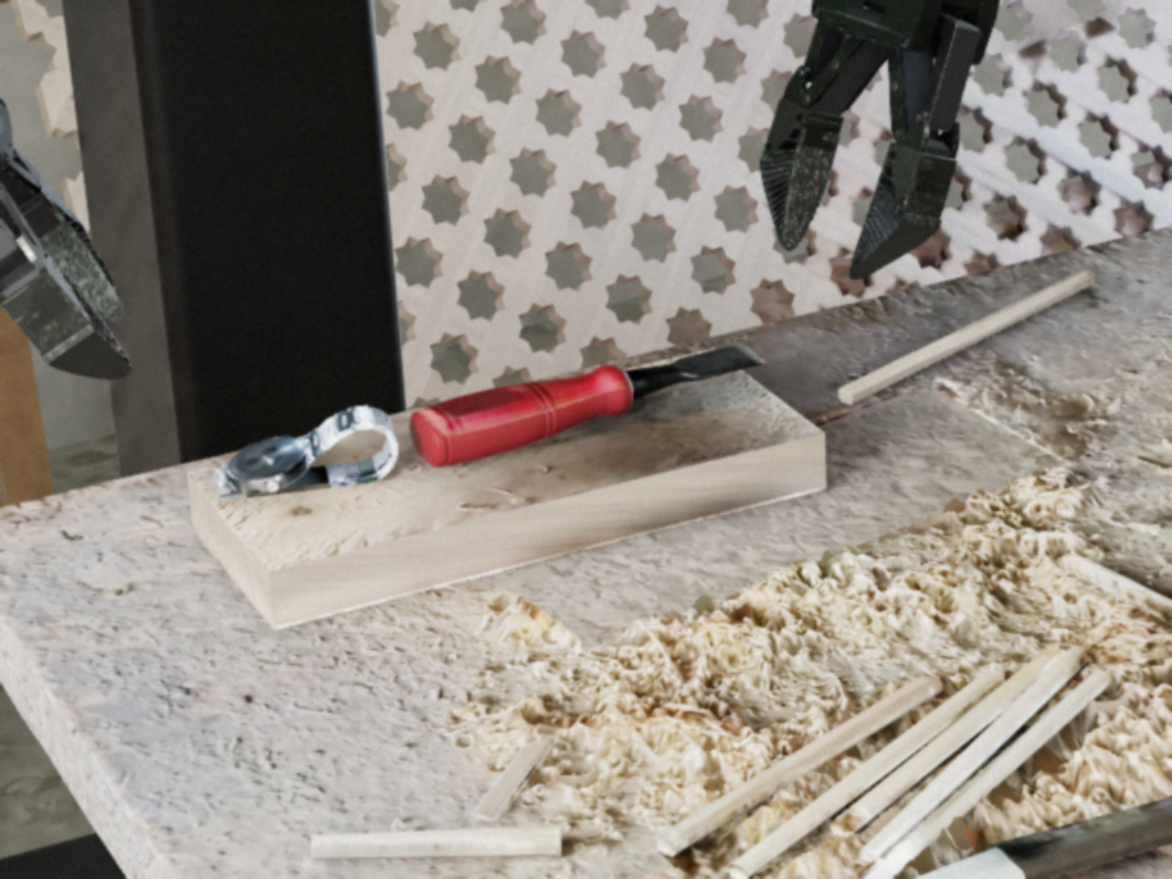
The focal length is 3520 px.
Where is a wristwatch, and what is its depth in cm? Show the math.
Pixel: (287, 463)
Edge pixels: (227, 462), (396, 440)
Size in pixels = √((396 - 227)² + (462 - 440)²) = 170 px
Physical size ≈ 8.6 cm
Distance = focal length · physical size / size in pixels = 3520 · 8.6 / 170 = 178.1 cm
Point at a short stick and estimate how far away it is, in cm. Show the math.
Pixel: (383, 844)
Edge pixels: (311, 846), (561, 840)
Size in pixels = √((561 - 311)² + (846 - 840)²) = 250 px
Physical size ≈ 10.7 cm
Distance = focal length · physical size / size in pixels = 3520 · 10.7 / 250 = 150.7 cm
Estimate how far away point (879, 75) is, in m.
3.49
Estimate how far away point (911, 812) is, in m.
1.49
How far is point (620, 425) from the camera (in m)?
1.79
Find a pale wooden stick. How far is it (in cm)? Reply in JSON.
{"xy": [1014, 310], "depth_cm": 194.7}
